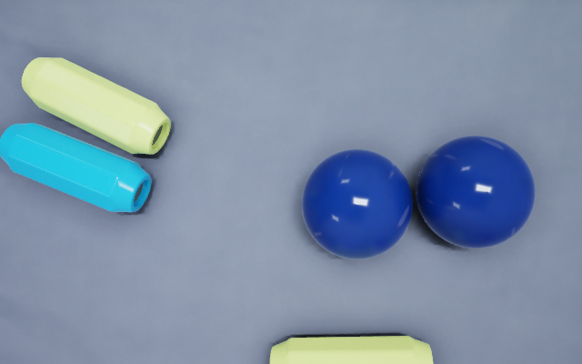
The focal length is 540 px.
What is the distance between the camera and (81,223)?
0.20 metres

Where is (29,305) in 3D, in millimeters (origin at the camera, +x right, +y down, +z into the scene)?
(-97, 46, 199)

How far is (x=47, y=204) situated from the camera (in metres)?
0.20

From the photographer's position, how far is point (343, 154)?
0.16 metres

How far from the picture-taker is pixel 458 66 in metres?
0.18

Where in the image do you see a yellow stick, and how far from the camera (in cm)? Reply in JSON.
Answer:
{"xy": [144, 130], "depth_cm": 17.7}

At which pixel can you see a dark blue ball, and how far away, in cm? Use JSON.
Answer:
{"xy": [353, 210], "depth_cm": 15.2}

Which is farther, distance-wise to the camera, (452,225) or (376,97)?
(376,97)

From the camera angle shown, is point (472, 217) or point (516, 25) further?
point (516, 25)

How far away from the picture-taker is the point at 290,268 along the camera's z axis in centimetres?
18.8

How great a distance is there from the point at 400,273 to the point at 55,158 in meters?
0.12

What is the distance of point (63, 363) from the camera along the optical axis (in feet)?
0.65

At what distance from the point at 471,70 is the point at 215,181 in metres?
0.10

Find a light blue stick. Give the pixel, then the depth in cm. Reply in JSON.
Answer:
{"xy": [45, 148], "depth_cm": 17.9}

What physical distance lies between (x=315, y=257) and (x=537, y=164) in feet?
0.27

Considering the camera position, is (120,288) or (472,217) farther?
(120,288)

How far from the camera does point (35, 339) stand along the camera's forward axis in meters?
0.20

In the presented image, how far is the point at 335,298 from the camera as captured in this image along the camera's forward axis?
7.32 inches

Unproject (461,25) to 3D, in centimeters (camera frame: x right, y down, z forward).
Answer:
(5.8, -5.4, 18.4)

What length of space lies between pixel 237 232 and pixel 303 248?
2.4 cm
